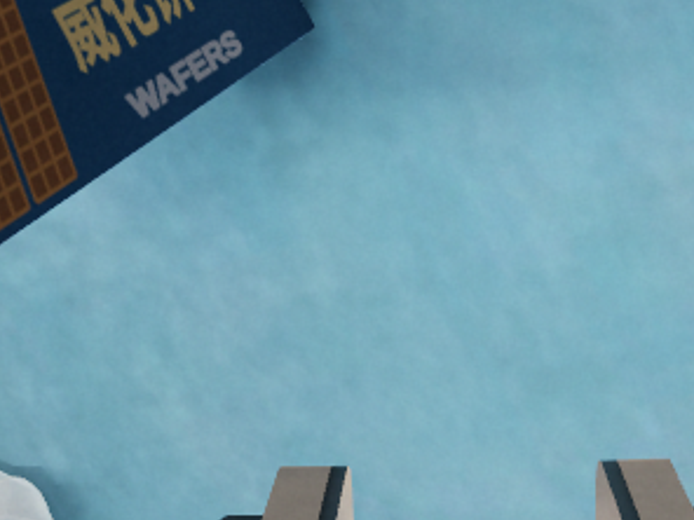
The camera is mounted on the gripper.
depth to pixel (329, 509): 143mm
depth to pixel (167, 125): 339mm
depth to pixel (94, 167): 321mm
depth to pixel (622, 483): 147mm
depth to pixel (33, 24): 317mm
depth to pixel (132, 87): 334mm
